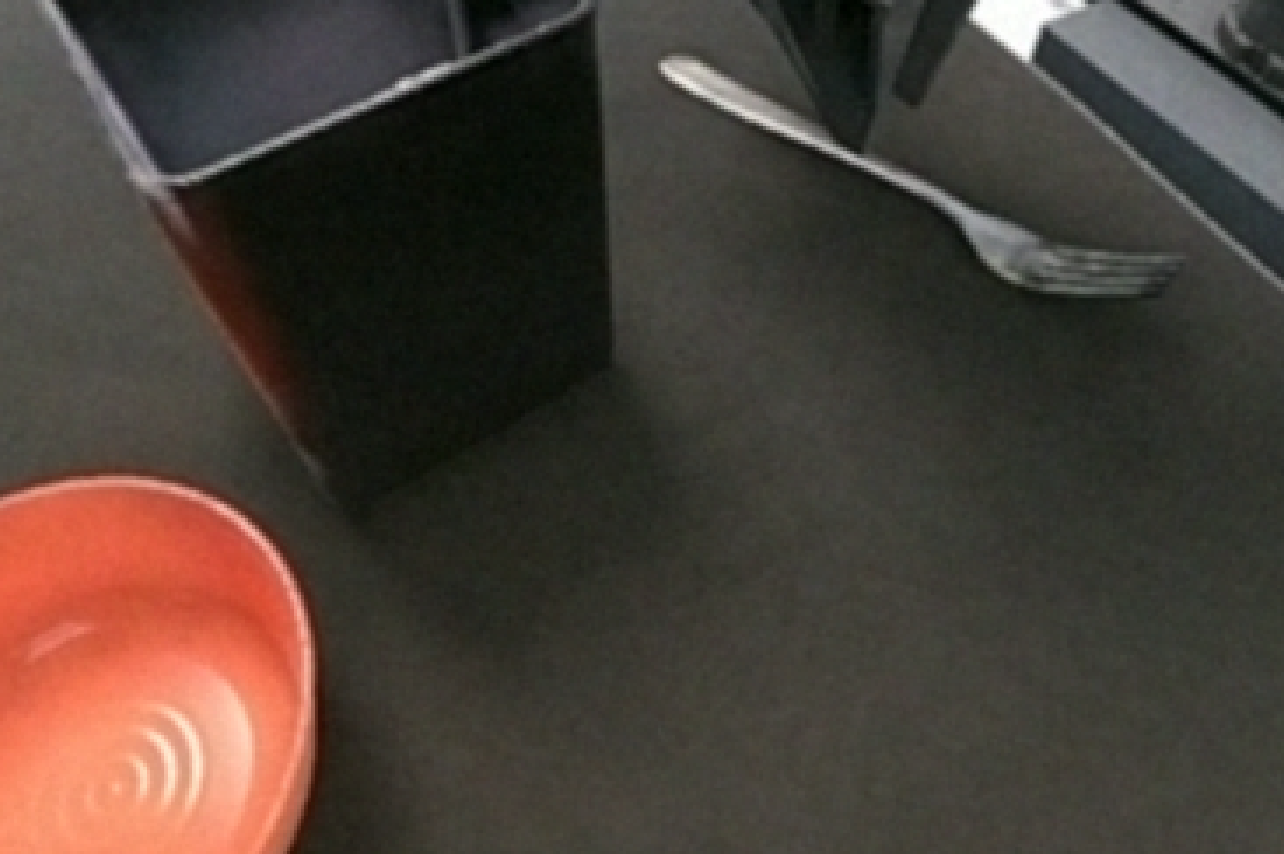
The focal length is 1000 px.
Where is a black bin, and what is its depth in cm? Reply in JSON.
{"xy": [225, 15], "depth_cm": 26.1}
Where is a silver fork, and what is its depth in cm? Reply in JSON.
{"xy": [1131, 281], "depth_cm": 30.5}
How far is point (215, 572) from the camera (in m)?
0.247
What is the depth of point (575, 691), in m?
0.250
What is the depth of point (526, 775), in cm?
23.8
